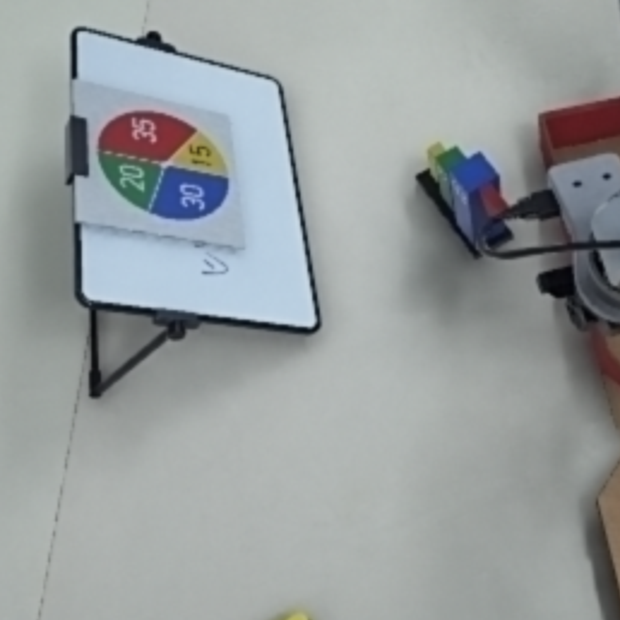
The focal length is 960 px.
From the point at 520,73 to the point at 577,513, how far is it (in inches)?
17.03

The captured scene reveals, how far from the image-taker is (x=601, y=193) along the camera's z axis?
0.60 metres

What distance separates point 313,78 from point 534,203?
407 mm

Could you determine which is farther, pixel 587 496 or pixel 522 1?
pixel 522 1

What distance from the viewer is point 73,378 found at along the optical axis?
860 mm

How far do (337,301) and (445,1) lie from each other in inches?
14.13

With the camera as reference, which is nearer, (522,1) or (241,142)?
(241,142)

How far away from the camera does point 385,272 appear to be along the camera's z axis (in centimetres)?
84.1

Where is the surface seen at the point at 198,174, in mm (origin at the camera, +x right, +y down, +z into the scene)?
(-96, -117, 836)

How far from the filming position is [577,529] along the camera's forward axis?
0.70 metres

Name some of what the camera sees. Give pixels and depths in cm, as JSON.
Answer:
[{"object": "whiteboard", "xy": [272, 205], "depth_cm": 86.5}, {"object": "printout", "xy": [155, 176], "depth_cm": 81.2}]

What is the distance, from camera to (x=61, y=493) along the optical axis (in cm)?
81.2

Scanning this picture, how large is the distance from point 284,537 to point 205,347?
7.38 inches

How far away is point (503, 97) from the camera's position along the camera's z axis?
904 mm

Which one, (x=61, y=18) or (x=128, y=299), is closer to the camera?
(x=128, y=299)

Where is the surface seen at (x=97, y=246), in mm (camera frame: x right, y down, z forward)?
(-164, -49, 757)

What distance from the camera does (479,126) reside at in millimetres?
894

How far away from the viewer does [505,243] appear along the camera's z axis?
32.61 inches
